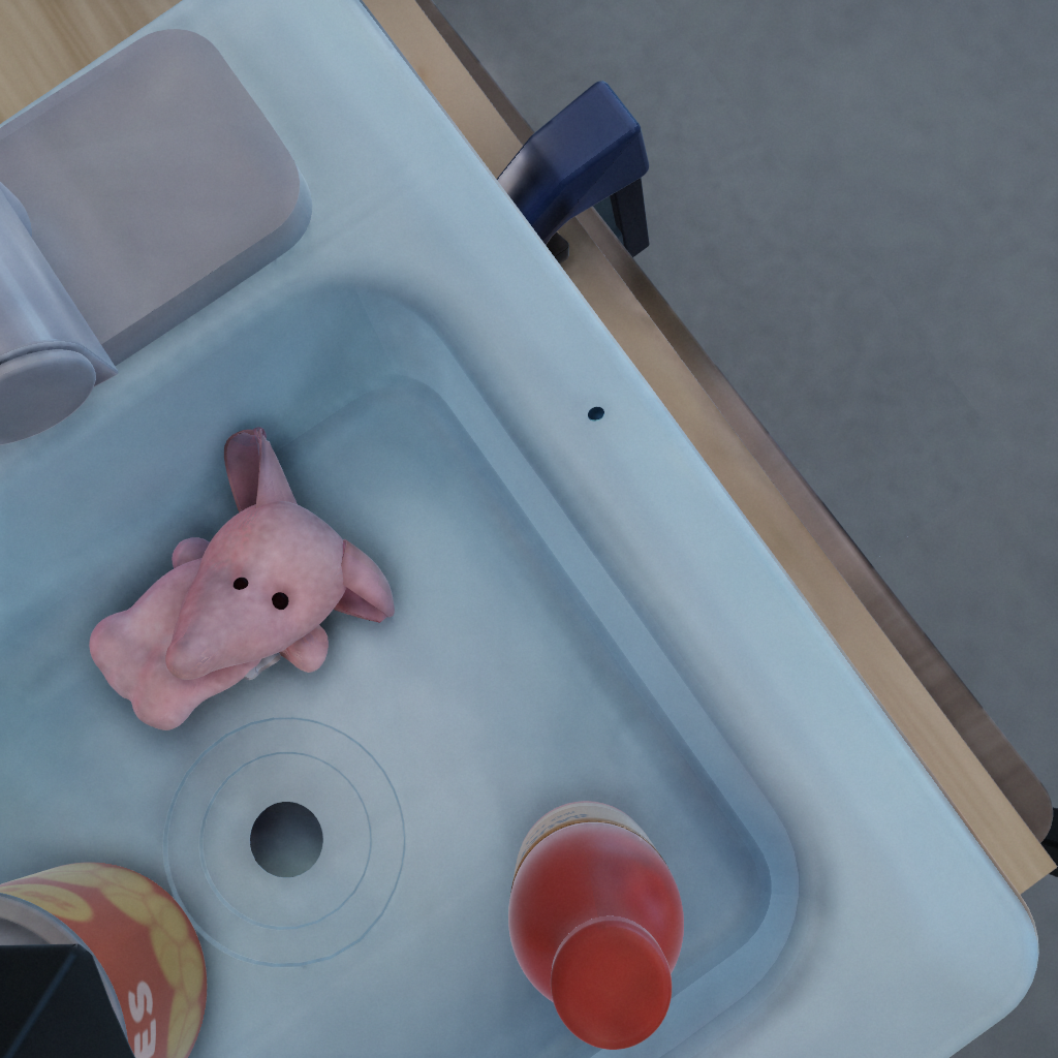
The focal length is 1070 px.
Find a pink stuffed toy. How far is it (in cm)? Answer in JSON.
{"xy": [262, 612], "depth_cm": 24.1}
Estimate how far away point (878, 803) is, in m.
0.21
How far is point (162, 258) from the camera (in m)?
0.22
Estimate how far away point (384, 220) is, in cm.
22.7
